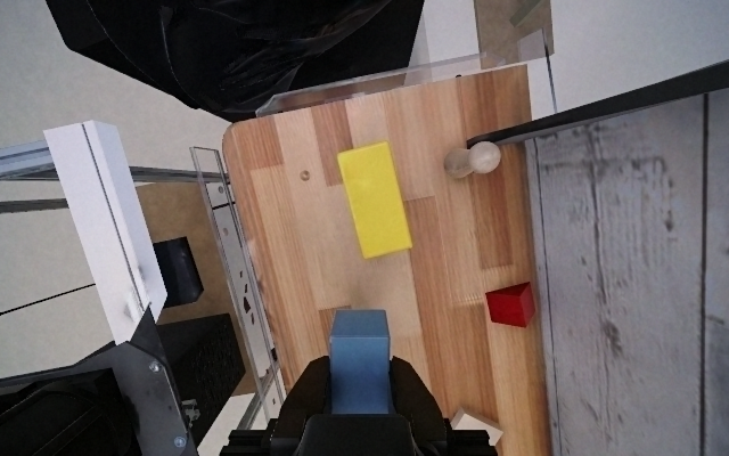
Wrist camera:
1. What's the depth of the yellow block seen at (x=374, y=180) in this frame? Round it. Write numbers in words.
Fifteen centimetres
2. Depth to the spot at (x=285, y=430), please. Round it. Write numbers in words.
Ten centimetres
3. Work out how far the red block seen at (x=514, y=306) is from the bare wooden pawn seen at (x=484, y=151). Round it. Write numbers in words.
Fourteen centimetres
4. Is the bare wooden pawn seen at (x=484, y=151) more than 8.8 centimetres from where the picture was taken? Answer yes or no.
Yes
5. Roughly how far is the yellow block seen at (x=374, y=180) from the spot at (x=283, y=204) in the actual scene? Round it. Write numbers in words.
Twelve centimetres
6. How far does the camera sit from the spot at (x=283, y=204)? Round it. Write numbers in words.
Twenty-three centimetres
7. The spot at (x=244, y=445) is how far from the spot at (x=363, y=221)? Round it. Write numbers in words.
Eleven centimetres
